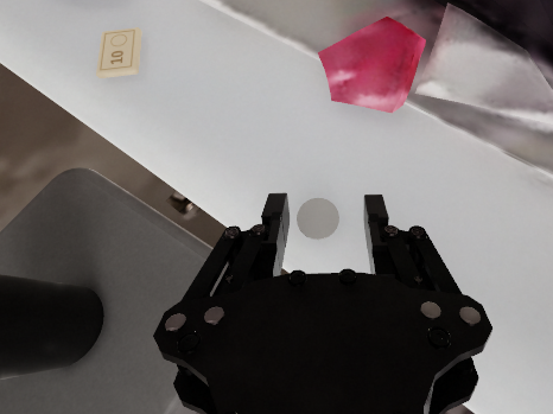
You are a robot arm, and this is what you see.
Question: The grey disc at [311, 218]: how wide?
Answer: around 23 mm

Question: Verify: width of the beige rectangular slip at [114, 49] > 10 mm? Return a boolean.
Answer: true

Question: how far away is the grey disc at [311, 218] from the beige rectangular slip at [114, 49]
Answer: around 175 mm

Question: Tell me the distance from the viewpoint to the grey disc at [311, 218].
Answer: around 190 mm

